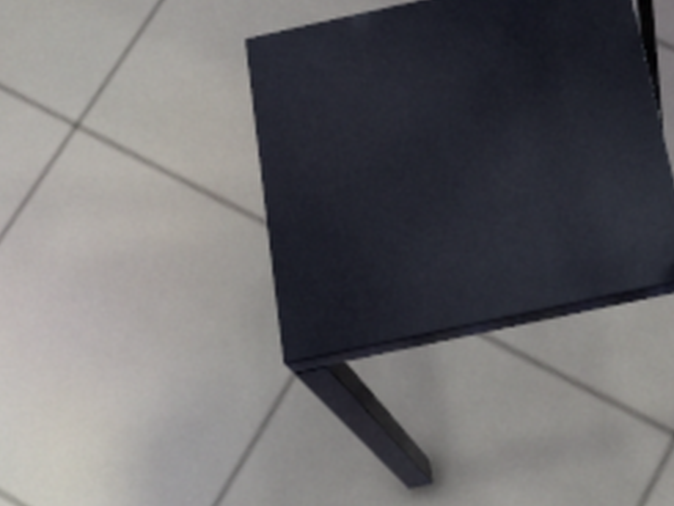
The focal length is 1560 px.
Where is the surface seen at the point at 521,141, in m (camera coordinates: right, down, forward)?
(0.130, -0.079, 1.096)

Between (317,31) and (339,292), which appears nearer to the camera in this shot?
(339,292)

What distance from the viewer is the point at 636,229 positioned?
3.455 feet

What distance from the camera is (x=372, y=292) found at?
1.084 meters

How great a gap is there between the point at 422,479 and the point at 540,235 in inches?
17.57

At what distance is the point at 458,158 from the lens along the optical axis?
43.42 inches

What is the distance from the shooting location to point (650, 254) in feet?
3.427

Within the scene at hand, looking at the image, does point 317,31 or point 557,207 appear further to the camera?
point 317,31

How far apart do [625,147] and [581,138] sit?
0.032 m

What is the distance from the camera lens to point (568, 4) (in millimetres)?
1124

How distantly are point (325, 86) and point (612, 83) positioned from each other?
20.9 centimetres

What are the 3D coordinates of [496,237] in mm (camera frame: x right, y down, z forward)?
(110, -10, 1076)

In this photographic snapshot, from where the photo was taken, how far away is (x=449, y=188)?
3.597 ft

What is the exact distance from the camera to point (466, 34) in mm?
1135

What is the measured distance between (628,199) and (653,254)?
4.4 centimetres

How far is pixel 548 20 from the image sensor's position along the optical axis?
3.684ft

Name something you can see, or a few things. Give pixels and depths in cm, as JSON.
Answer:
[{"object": "black chair", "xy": [513, 141], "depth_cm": 109.7}]
